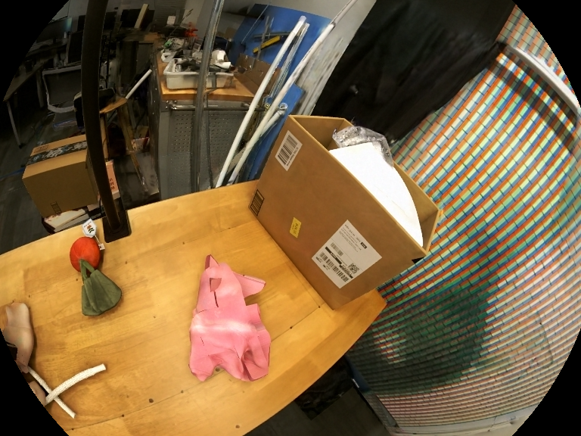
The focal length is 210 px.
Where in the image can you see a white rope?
[100,367]

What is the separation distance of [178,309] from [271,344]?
0.709ft

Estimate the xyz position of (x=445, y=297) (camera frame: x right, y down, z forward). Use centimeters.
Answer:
(62.7, 32.4, 66.8)

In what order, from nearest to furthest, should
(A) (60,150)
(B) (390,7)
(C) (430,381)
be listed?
(B) (390,7)
(A) (60,150)
(C) (430,381)

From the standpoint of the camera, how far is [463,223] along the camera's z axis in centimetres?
58.7

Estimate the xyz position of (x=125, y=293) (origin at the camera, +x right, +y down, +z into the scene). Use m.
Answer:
(-0.352, 0.161, 0.343)

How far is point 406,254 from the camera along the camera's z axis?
346 millimetres

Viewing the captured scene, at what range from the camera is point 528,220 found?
15.12 inches

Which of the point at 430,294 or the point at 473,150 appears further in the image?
the point at 430,294

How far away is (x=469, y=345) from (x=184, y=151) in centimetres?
172.2

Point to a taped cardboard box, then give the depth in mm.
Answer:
(63, 185), 508 mm

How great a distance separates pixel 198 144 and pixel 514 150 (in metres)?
1.292

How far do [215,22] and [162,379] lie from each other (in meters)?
1.121

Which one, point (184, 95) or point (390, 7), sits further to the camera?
point (184, 95)

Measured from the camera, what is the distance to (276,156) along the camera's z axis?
1.588 ft

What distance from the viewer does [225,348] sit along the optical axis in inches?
12.96

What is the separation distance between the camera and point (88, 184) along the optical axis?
1.985ft

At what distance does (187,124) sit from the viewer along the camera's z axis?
0.944m

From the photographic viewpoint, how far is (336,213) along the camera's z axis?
1.370 feet

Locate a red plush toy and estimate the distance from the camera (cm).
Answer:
[97, 299], 27.1 cm
